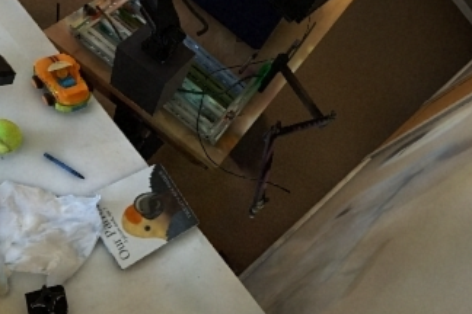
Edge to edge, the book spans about 18.3 cm.
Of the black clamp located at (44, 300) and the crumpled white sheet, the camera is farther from the crumpled white sheet.
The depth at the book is 77.1 cm.
